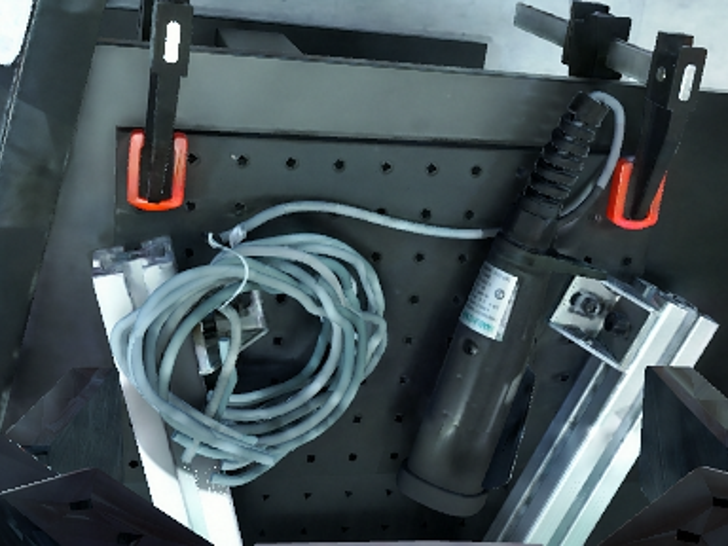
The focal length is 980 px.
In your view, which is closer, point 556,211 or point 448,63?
point 556,211

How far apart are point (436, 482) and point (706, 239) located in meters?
0.220

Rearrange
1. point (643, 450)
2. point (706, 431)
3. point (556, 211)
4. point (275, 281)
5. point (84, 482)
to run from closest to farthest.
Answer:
point (84, 482) → point (706, 431) → point (643, 450) → point (275, 281) → point (556, 211)

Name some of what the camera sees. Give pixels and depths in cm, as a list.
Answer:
- corded black cylinder (459, 431): 55.3 cm

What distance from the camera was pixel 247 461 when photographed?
20.56 inches

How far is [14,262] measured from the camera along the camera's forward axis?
1.623 ft

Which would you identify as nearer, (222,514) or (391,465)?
(222,514)

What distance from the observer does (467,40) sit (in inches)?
48.52

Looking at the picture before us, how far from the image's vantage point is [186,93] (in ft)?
1.626

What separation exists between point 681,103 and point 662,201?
0.085 meters

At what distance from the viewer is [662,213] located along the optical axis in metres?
0.584

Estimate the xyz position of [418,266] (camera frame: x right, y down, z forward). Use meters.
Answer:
(0.030, -0.004, 0.547)

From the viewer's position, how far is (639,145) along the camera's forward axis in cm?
54.0

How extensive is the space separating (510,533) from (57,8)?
1.322 ft

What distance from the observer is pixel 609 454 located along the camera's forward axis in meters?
0.588

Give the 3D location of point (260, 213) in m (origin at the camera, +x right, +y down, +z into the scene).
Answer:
(-0.052, -0.030, 0.496)

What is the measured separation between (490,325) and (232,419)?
0.147m

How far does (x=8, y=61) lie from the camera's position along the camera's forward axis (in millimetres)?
459
